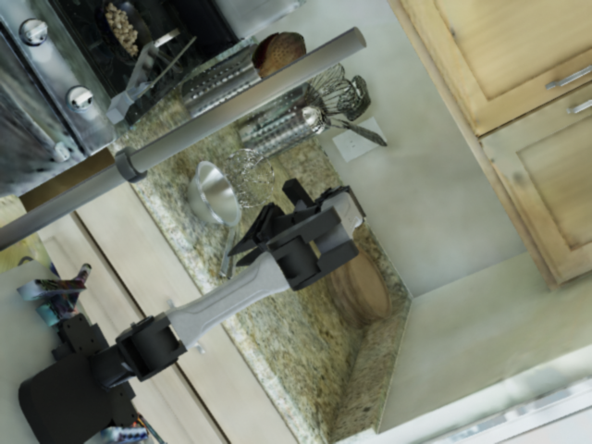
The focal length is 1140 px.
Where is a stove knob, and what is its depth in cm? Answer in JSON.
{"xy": [80, 104], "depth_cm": 201.0}
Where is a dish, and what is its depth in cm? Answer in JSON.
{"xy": [196, 195], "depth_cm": 219.2}
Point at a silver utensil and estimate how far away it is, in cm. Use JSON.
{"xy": [230, 238], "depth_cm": 228.3}
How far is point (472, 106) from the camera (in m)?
2.279
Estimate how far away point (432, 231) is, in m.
2.752
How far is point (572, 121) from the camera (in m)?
2.245
